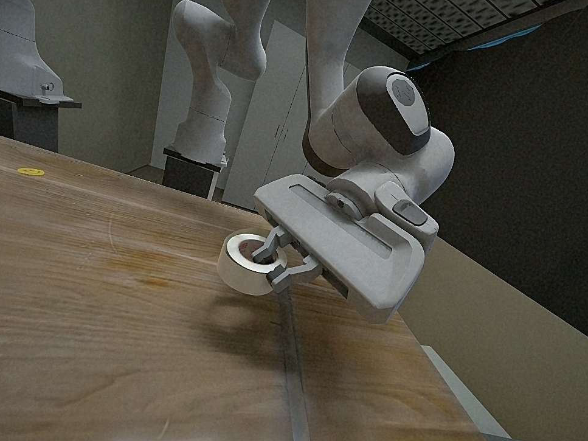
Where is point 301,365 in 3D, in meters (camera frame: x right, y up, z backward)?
(0.008, -0.149, -0.223)

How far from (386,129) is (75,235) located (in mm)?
380

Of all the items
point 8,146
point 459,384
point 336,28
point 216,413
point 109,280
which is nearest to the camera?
point 216,413

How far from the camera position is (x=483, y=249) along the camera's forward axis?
127.9cm

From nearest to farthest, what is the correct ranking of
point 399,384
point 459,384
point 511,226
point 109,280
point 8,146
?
point 109,280, point 399,384, point 8,146, point 459,384, point 511,226

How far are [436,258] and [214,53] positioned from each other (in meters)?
1.708

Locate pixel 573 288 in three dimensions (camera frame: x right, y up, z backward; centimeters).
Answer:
(123.3, -29.6, -91.8)

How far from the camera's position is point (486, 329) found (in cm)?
113.5

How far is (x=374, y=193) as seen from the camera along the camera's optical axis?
21.2 centimetres

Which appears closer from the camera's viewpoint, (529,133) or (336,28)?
(336,28)

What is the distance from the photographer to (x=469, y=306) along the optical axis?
1.236 meters

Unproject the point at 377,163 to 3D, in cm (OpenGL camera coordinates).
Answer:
(9.6, 6.5, -23.8)

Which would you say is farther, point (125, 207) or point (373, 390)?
point (125, 207)

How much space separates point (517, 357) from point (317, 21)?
1.553 metres

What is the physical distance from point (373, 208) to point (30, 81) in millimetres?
931

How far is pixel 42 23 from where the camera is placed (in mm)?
1103

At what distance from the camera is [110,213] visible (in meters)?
0.320

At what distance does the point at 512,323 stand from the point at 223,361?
1480mm

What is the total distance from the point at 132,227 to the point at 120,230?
0.052ft

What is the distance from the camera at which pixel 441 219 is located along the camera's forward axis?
1597mm

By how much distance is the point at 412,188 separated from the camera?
238 millimetres

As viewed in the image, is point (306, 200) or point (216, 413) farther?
point (306, 200)

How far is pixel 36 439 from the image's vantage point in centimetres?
12.6
